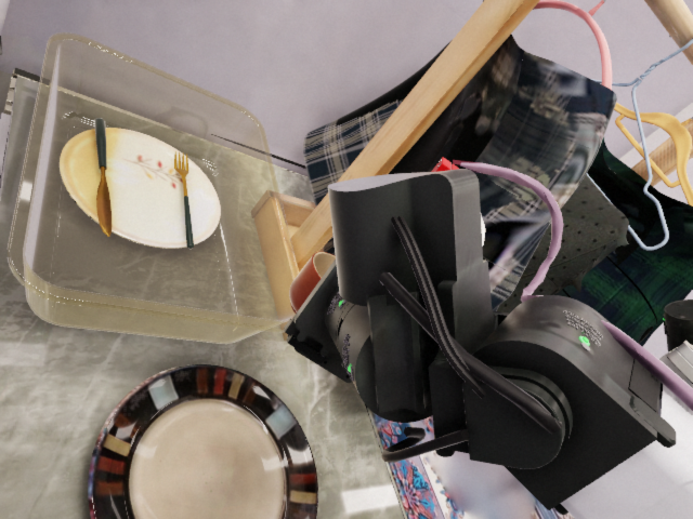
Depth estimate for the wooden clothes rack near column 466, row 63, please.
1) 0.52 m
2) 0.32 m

1

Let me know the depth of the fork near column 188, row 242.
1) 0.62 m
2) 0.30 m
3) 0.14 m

1

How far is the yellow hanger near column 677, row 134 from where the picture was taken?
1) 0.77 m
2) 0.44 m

1

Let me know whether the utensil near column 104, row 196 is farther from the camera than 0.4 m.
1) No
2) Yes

2

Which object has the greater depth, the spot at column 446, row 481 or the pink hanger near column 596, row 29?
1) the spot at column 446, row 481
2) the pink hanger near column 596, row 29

1

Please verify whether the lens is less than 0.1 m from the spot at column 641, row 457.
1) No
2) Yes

1

